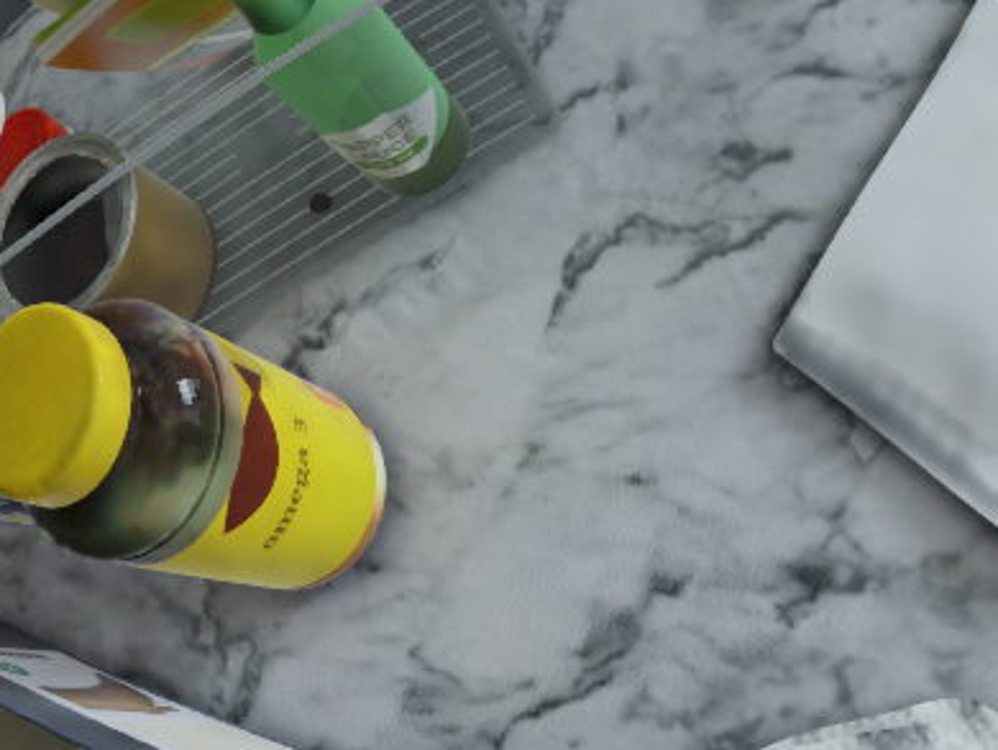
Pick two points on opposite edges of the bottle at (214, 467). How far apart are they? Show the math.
Real span ~ 7.4 cm
Edge pixels: (183, 573), (248, 353)
Apparent span = sqrt((248 - 183)**2 + (573 - 353)**2) = 229 px
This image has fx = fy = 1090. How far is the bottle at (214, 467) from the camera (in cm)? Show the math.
Distance = focal length * real span / apparent span = 1090 * 7.4 / 229 = 35.2 cm
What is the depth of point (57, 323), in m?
0.276
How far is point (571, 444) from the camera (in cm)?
40.0
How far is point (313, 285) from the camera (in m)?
0.446
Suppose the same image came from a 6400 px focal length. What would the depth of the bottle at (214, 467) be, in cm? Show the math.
Distance = focal length * real span / apparent span = 6400 * 7.4 / 229 = 206.8 cm
